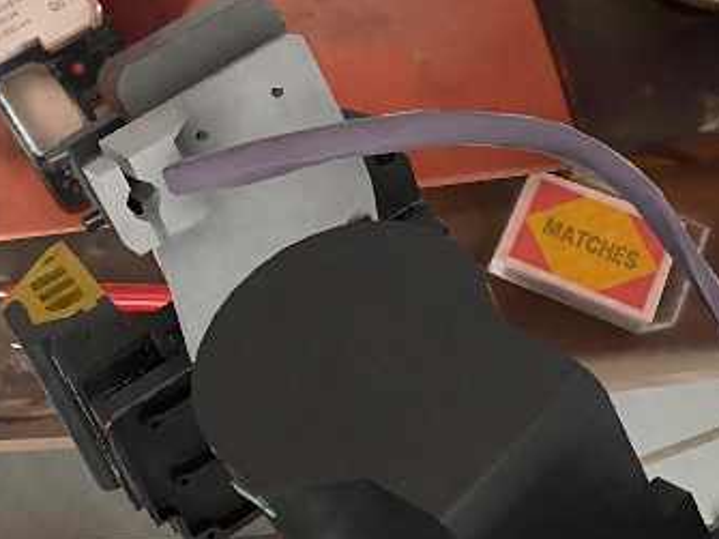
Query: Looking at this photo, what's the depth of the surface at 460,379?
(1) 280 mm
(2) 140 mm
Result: 1
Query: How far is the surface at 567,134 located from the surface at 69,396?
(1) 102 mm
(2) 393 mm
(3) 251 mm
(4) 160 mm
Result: 4
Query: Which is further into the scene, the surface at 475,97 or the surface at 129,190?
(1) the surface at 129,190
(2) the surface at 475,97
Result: 2
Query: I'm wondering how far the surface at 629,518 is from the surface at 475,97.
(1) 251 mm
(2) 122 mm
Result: 1
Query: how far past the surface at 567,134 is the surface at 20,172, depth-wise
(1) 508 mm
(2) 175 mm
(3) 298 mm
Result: 2
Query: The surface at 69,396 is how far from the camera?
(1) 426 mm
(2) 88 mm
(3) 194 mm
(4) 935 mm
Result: 1
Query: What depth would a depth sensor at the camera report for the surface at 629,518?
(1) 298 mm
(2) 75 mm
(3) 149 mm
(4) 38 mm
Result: 1
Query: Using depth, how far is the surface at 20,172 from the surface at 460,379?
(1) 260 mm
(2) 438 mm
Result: 1
